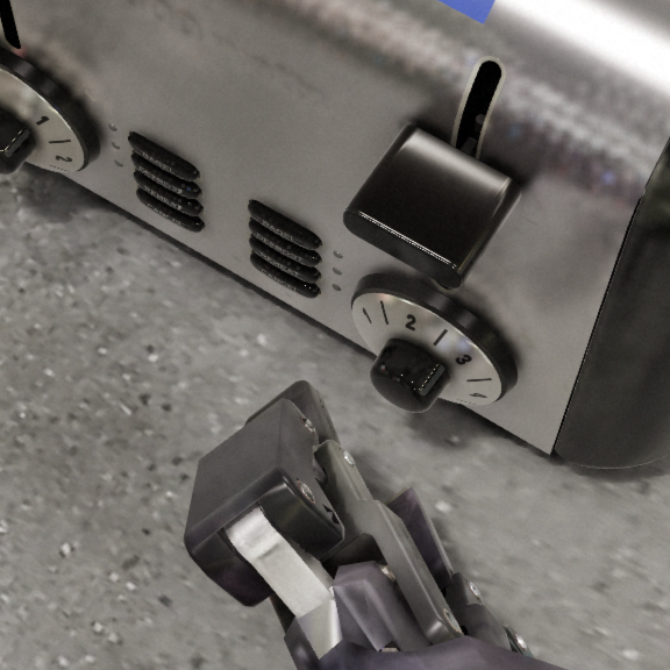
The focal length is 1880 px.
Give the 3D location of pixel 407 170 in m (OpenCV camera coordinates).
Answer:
(0.016, -0.037, 0.427)

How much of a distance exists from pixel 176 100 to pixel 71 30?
0.033 m

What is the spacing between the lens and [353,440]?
56.0cm

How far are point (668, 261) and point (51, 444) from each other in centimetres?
21.2

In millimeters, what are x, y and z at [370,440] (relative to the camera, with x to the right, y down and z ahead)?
(11, 31, 560)

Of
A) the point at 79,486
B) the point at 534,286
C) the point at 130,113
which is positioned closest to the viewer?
the point at 534,286

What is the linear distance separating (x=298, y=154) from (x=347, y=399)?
109 mm

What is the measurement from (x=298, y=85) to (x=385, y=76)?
0.030 metres

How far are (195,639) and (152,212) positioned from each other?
128 mm

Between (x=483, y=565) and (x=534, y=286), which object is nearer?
(x=534, y=286)

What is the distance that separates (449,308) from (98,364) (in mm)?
125

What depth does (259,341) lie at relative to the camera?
57.3cm

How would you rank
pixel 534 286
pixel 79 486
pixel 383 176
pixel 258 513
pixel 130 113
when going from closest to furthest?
pixel 258 513 → pixel 383 176 → pixel 534 286 → pixel 130 113 → pixel 79 486

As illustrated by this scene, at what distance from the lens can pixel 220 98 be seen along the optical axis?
47.8 cm

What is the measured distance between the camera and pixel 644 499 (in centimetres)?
55.4

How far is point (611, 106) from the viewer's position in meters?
0.404

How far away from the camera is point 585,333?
471 mm

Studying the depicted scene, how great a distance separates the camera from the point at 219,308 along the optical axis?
1.895ft

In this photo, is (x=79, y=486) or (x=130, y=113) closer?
(x=130, y=113)

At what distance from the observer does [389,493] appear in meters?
0.553

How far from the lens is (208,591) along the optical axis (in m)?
0.539

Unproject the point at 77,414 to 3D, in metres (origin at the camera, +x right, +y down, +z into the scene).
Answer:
(-0.077, 0.024, 0.562)
